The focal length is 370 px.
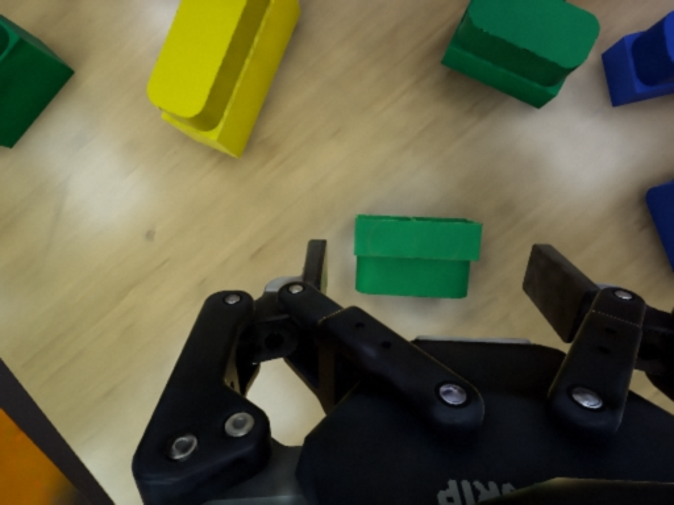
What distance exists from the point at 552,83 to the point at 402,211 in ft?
0.325

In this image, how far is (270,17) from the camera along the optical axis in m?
0.187

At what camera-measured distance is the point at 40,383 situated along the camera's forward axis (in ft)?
0.763

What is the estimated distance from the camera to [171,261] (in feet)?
0.745

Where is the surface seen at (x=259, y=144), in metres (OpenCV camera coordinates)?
(-0.046, -0.065, 0.223)

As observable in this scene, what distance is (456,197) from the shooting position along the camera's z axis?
217mm

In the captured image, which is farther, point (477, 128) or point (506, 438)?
point (477, 128)

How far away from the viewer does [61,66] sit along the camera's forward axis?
0.718 ft

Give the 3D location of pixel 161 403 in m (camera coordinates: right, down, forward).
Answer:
(-0.035, 0.030, 0.075)

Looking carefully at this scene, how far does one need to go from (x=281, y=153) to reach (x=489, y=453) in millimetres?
192

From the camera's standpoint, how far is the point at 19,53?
0.196 m

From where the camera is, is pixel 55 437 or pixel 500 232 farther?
pixel 55 437

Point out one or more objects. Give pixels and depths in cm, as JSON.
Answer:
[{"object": "yellow block", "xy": [204, 40], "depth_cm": 16.5}, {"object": "green block", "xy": [531, 48], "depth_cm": 17.5}]

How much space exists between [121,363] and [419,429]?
0.721 ft

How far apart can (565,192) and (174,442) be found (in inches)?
8.97

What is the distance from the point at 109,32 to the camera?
0.228 metres

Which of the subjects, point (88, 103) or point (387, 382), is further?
point (88, 103)

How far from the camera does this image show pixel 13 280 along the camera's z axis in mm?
233
